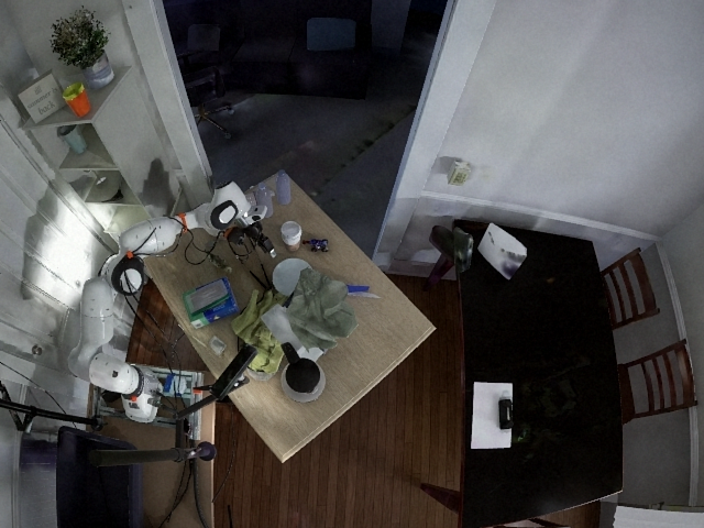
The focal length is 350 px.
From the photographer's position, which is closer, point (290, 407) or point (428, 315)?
point (290, 407)

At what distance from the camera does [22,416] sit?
3.131ft

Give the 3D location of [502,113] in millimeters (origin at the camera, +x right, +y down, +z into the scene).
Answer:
(577, -577, 1171)

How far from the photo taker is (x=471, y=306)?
1.577 metres

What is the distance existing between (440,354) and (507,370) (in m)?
0.798

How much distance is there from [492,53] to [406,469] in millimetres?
2184

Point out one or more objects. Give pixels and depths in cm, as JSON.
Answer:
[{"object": "bag box", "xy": [204, 299], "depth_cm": 124.5}, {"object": "sign", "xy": [45, 92], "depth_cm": 76.2}, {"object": "office chair", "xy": [211, 88], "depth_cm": 249.1}, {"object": "potted plant", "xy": [76, 36], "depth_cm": 70.2}, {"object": "kettle", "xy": [298, 377], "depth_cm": 104.0}, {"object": "grey green cloth", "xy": [309, 322], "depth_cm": 109.4}]

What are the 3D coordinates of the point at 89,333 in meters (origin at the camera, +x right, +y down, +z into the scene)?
(-0.774, 0.206, 0.813)

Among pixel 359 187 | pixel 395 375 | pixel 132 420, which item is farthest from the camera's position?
pixel 359 187

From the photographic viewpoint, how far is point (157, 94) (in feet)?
3.640

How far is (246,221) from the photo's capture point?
121.7 centimetres

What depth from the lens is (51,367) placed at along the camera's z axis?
122.1 centimetres

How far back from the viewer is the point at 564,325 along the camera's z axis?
5.166 ft

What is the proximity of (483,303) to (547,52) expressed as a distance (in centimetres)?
113.8

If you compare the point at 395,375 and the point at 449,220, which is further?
the point at 395,375

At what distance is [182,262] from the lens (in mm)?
1393

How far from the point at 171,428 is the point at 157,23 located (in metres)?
1.489

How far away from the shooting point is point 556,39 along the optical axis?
0.836 m
